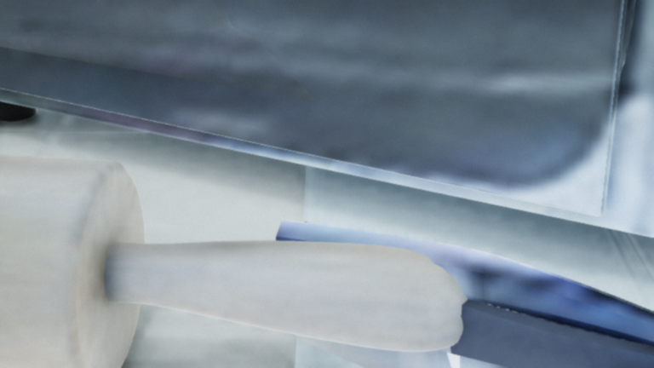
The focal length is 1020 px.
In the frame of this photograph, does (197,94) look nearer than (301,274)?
No

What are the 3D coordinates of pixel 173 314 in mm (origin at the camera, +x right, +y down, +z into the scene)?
(-46, 39, 306)

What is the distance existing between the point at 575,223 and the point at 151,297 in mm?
170

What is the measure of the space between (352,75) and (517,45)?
0.189ft

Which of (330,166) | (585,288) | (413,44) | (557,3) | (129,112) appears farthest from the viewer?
(129,112)

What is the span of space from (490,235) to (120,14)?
6.12 inches

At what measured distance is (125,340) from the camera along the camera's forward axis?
0.28 m

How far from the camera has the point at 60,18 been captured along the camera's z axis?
38.6cm

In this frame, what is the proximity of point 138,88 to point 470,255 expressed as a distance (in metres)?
0.18

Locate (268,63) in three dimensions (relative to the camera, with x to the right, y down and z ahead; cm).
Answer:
(-2.0, -4.1, 34.9)

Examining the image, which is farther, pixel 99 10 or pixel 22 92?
pixel 22 92

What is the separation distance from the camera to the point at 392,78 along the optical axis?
32.8 cm

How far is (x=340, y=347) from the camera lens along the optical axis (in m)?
0.27

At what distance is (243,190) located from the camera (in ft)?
1.27

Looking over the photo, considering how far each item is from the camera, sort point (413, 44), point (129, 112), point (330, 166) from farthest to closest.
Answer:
point (129, 112) > point (330, 166) > point (413, 44)

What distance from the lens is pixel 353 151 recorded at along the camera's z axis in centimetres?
34.6

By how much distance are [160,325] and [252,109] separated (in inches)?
3.68

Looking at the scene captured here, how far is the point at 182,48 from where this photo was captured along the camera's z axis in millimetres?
364

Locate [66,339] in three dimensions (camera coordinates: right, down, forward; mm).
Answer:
(-61, 37, 239)

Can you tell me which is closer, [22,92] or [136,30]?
[136,30]

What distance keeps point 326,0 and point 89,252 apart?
0.413 feet

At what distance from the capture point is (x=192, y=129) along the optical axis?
1.236 ft

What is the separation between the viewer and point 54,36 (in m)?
0.39
